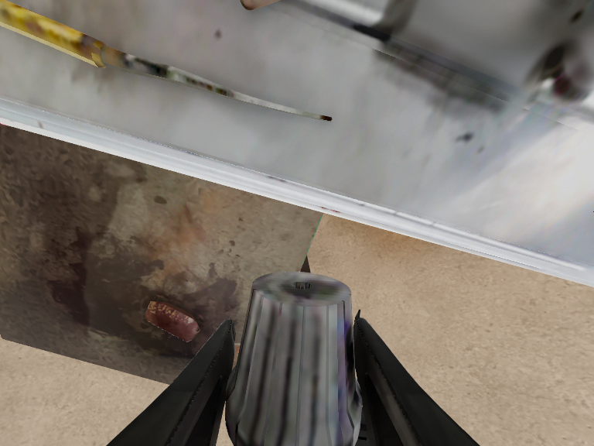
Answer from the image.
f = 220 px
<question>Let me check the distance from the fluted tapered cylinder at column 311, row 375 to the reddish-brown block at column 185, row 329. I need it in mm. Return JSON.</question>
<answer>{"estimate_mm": 472}</answer>
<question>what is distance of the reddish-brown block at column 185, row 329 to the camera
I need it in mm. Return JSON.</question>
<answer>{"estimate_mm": 441}</answer>
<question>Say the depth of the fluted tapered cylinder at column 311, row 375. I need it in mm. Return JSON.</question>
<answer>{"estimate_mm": 64}</answer>
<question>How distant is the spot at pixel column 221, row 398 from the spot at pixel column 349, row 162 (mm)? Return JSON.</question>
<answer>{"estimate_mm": 138}</answer>
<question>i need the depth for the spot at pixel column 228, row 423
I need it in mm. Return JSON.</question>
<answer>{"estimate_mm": 72}</answer>
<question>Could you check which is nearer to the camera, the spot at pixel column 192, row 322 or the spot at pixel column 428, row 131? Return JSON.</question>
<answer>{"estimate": "spot at pixel column 428, row 131"}</answer>
